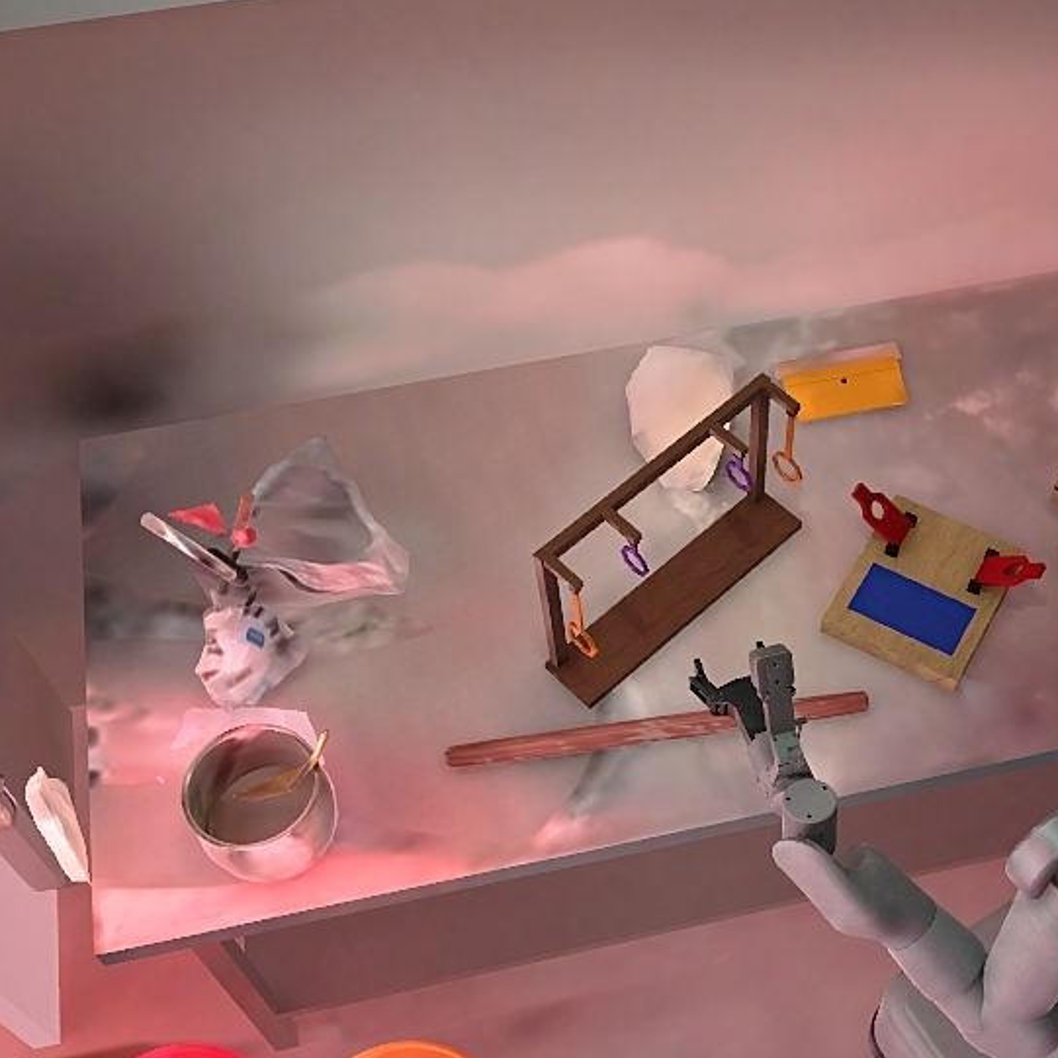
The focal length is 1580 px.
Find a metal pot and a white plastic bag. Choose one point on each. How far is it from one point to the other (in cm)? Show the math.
Metal pot: at (266, 822), depth ≈ 199.6 cm
White plastic bag: at (237, 663), depth ≈ 201.8 cm
Difference across the image ≈ 20.3 cm
Depth difference = 201.8 - 199.6 = 2.2 cm
Distance = √(difference across the image² + depth difference²) = √(20.3² + 2.2²) = 20.4 cm
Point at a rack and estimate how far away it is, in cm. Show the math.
Pixel: (716, 560)
Edge pixels: (547, 643), (793, 432)
Apparent size = √((793 - 547)² + (643 - 432)²) = 324 px
Physical size ≈ 42.3 cm
Depth = focal length × physical size / apparent size = 1580 × 42.3 / 324 = 206.3 cm
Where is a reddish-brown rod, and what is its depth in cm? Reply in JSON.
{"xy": [703, 722], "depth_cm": 205.2}
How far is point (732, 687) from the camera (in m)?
1.82
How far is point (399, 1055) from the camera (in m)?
2.24
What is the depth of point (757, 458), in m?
2.16
